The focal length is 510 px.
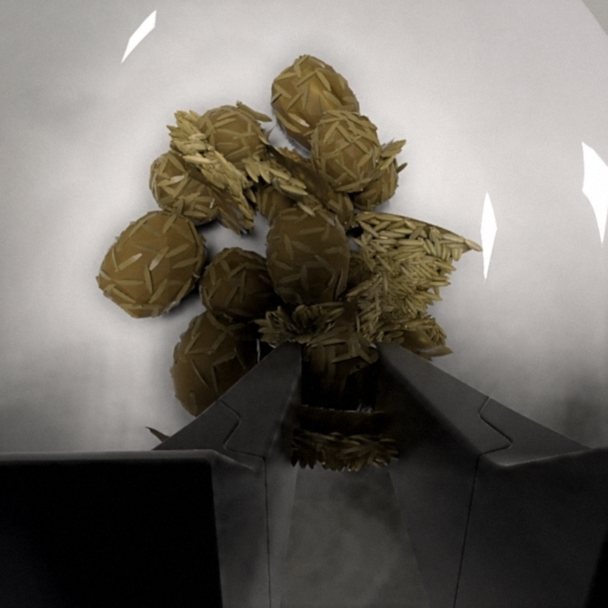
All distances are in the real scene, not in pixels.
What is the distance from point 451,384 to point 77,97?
0.108 meters

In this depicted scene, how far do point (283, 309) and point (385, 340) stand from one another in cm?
5.2

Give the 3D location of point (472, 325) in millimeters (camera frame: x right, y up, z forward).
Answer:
(57, -7, 171)

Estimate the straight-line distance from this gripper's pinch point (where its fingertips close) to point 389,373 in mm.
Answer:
22

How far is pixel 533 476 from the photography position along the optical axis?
0.163 feet

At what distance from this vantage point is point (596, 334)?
15.6 cm

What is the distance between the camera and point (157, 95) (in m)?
0.136

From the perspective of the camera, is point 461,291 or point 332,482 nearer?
point 332,482

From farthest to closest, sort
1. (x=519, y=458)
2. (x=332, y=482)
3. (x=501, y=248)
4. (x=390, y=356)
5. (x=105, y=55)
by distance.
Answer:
(x=501, y=248) > (x=332, y=482) > (x=105, y=55) > (x=390, y=356) > (x=519, y=458)

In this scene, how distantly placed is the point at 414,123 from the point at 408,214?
0.097ft

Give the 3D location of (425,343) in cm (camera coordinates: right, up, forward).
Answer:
(3.7, -1.2, 15.4)

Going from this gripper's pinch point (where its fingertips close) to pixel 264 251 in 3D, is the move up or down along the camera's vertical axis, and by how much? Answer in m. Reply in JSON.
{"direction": "up", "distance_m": 0.029}

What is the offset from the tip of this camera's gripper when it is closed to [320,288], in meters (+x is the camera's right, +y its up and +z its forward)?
(-0.002, 0.017, 0.008)

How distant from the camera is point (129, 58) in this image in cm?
12.9

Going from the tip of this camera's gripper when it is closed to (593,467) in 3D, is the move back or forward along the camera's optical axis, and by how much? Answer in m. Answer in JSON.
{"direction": "back", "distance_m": 0.072}

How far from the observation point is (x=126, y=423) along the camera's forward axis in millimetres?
129

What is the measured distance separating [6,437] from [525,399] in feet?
0.466

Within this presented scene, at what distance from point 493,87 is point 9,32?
5.18 inches

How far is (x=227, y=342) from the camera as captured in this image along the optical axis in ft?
0.399

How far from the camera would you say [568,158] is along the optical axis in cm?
16.0

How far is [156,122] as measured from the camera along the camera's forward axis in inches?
5.35

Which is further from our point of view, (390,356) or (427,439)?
(390,356)

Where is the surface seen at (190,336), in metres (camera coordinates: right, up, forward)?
(-0.028, -0.008, 0.124)

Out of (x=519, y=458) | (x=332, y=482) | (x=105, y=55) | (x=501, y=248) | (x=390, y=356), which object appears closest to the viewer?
(x=519, y=458)

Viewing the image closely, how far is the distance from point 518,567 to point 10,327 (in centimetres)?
11.0

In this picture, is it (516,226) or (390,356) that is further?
(516,226)

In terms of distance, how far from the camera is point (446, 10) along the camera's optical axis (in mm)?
147
